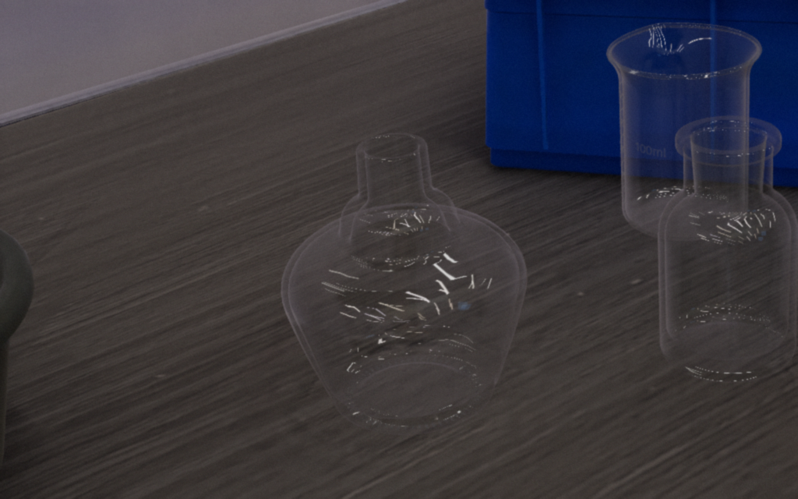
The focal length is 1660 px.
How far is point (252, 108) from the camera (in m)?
0.802
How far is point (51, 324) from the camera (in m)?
0.619
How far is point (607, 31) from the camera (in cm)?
66.9
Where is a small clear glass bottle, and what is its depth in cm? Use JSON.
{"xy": [739, 284], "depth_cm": 52.5}
